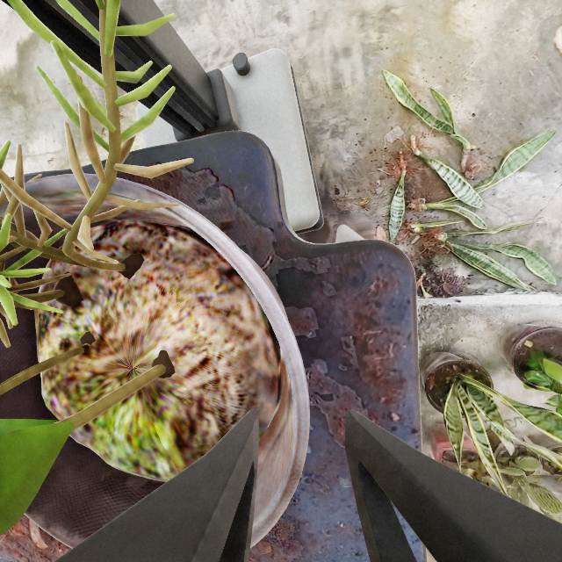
- Give me the depth of the green plant stem seen at (8,192). Give it in mm. Number only.
= 80
- Say the depth of point (374,104). Give it in mm. Number only.
= 790
- dist the green plant stem seen at (8,192) to the snake plant seen at (452,390), in mm? Number only.
= 824
- Is the snake plant seen at (452,390) located more distant from the camera compared to the broad leaved plant seen at (24,450)? Reply YES or NO.
= YES
- Please compute the straight-line distance between the broad leaved plant seen at (24,450) and point (374,104). Give it in mm. Number only.
= 1001
- how far apart point (80,401) and point (0,147)
Give it in mm. Number only.
= 1560
- Estimate the camera's range to point (0,147). Give it in mm. Number only.
= 1071
